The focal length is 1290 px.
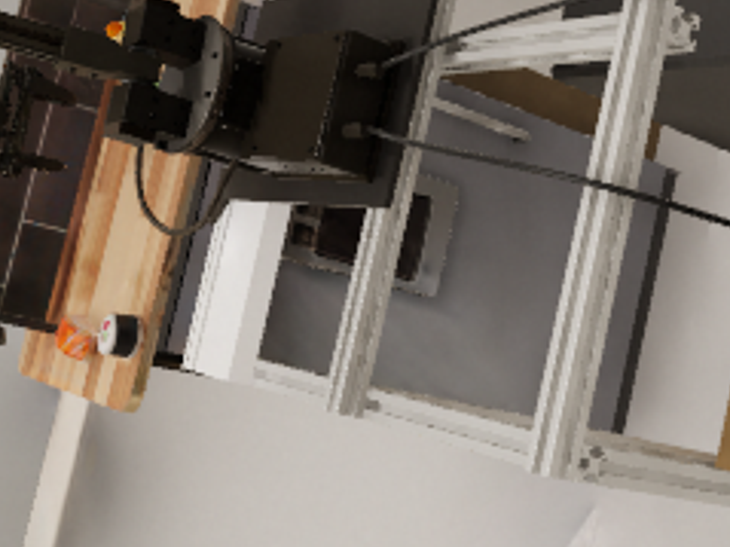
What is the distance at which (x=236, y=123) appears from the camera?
3.001 feet

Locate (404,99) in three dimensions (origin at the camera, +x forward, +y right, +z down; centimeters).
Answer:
(83.9, 2.6, -11.3)

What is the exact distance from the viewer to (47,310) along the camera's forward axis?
1.35 metres

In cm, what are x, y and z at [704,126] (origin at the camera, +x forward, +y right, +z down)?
(103.2, 27.5, -11.9)

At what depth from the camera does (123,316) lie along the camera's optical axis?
1143mm

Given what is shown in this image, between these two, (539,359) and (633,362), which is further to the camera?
(633,362)

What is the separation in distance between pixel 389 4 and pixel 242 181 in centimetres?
20.0

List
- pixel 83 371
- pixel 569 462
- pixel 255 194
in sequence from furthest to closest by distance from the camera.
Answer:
1. pixel 83 371
2. pixel 255 194
3. pixel 569 462

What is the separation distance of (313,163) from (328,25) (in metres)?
0.15

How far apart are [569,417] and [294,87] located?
326 mm

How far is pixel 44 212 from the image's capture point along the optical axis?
4.401 ft

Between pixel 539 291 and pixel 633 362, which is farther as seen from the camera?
pixel 633 362

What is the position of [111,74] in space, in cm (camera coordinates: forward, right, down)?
(90.6, -17.3, -13.6)

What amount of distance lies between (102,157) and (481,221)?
0.39m

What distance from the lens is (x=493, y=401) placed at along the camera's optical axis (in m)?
1.37

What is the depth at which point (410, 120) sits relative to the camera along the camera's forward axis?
0.84m

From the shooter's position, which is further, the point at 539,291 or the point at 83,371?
the point at 539,291

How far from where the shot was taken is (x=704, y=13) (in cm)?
86.4

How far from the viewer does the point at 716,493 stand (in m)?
0.73

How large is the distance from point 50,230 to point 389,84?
1.987ft

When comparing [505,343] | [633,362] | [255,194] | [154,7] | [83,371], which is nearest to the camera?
[154,7]

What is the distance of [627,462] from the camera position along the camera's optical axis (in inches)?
27.02

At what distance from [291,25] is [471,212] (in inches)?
15.77
